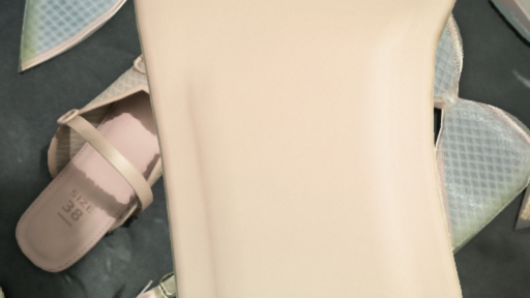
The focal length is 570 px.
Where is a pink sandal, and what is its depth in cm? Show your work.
Pixel: (89, 202)
Edges: (57, 121), (132, 217)
Size in pixels = sqrt((132 - 57)**2 + (217 - 121)**2) = 122 px
Actual size ~ 9.1 cm
Depth = focal length * actual size / size in pixels = 570 * 9.1 / 122 = 42.5 cm
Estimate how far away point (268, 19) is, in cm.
14.5
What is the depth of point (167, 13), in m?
0.15
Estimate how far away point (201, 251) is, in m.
0.14
